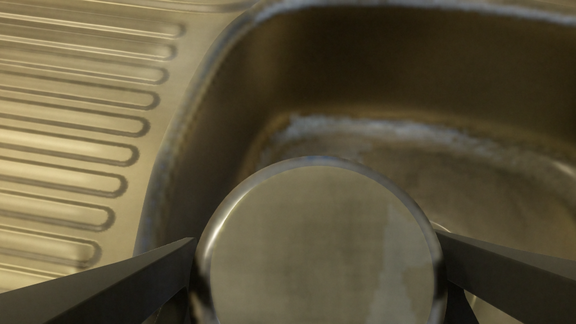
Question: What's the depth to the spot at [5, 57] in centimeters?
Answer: 35.2 centimeters

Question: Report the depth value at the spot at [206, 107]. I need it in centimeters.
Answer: 35.1 centimeters

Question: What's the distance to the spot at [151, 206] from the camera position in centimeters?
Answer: 29.5 centimeters

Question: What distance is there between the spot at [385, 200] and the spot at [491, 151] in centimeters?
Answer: 45.5 centimeters

